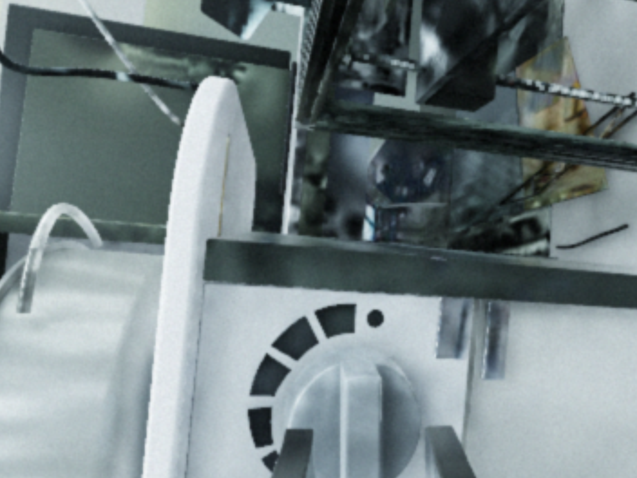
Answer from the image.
Tell me the distance between the camera and the stove knob at <371, 442>. A rough figure will do. -> The depth is 11 cm.
Tell me the distance between the camera and the spot at <612, 343>. A rough figure will do. -> The depth is 15 cm.
Tell me the distance between the camera and the spot at <386, 473>. A rough figure will do. -> The depth is 12 cm.
Tell me the distance between the camera and the spot at <275, 252>. A rough figure will do. -> The depth is 12 cm.
Tell me the distance between the camera and the spot at <102, 64>. A rough figure will do. -> The depth is 65 cm.
Tell me the distance between the camera and the spot at <223, 382>. A rough figure will do. -> The depth is 13 cm.
Of the spot at <516, 297> and the spot at <96, 143>, which is a longer way from the camera? -> Farther: the spot at <96, 143>
distance the stove knob at <371, 442> and the spot at <96, 143>
A rough figure will do. -> Approximately 67 cm.
